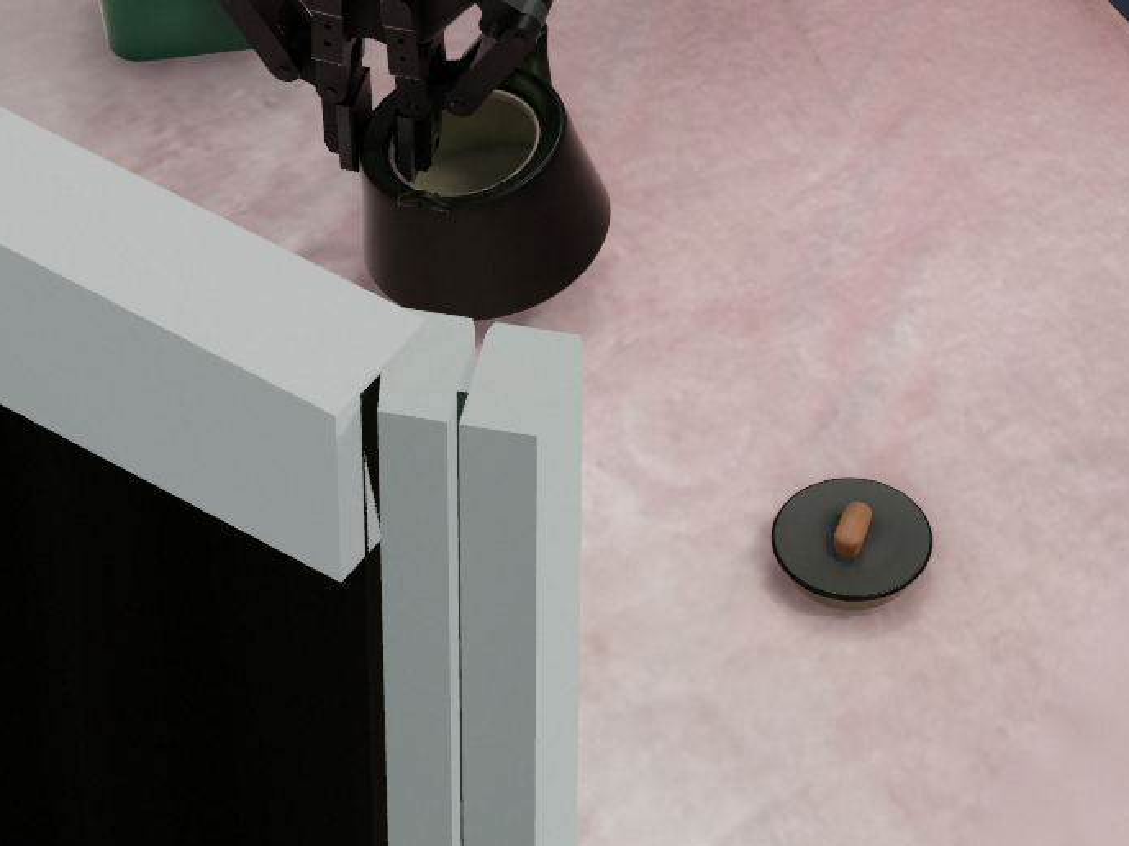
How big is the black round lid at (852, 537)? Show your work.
Actual span ≈ 5.5 cm
Edge pixels: (799, 591), (899, 491)
Span in pixels = √((899 - 799)² + (591 - 491)²) = 141 px
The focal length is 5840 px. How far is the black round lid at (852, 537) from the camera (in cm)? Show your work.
Depth = focal length × actual span / span in pixels = 5840 × 5.5 / 141 = 227.8 cm
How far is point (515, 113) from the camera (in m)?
2.236
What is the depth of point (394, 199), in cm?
217.3
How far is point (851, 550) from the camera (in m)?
2.125
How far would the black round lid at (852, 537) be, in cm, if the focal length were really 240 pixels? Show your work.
Depth = focal length × actual span / span in pixels = 240 × 5.5 / 141 = 9.4 cm
